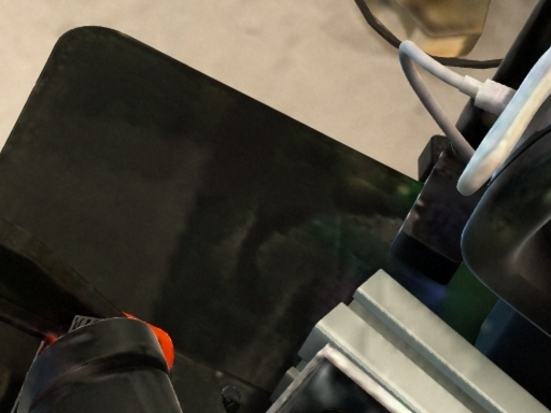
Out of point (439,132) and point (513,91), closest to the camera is point (513,91).
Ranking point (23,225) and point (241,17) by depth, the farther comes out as point (241,17).
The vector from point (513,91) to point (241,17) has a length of 128 cm.
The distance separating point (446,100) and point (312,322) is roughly 125 cm.
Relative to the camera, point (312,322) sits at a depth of 98 cm.
